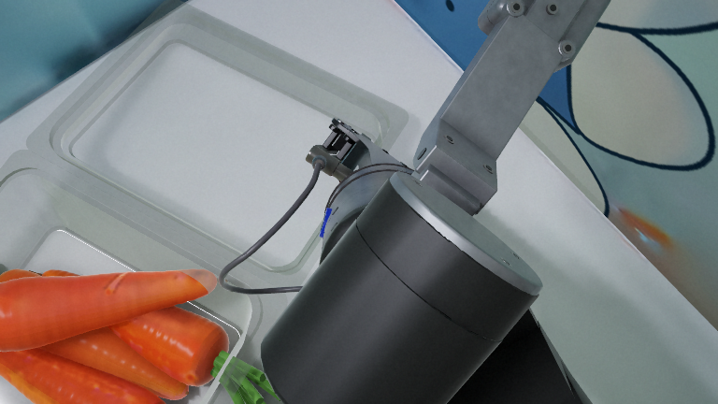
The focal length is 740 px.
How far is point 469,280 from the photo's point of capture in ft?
0.674

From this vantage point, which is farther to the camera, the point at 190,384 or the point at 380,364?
the point at 190,384

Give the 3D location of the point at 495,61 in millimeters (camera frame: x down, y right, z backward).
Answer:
(-59, 57, -308)

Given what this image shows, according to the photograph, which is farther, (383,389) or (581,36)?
(581,36)

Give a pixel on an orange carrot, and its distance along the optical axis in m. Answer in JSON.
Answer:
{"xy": [185, 359], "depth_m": 0.468}

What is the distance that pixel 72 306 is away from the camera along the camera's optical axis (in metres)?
0.459

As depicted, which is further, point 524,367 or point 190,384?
point 190,384

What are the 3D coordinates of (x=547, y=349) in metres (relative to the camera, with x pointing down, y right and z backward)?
(0.053, 0.067, -0.264)

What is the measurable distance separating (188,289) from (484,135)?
0.851 ft

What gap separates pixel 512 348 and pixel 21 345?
0.321 metres

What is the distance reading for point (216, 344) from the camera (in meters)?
0.477

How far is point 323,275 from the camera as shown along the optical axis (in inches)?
8.92

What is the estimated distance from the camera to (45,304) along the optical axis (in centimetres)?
45.2

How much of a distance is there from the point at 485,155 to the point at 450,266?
0.105 meters

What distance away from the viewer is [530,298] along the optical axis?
0.714 feet

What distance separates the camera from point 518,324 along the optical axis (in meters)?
0.275

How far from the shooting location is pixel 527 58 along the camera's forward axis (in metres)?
0.311
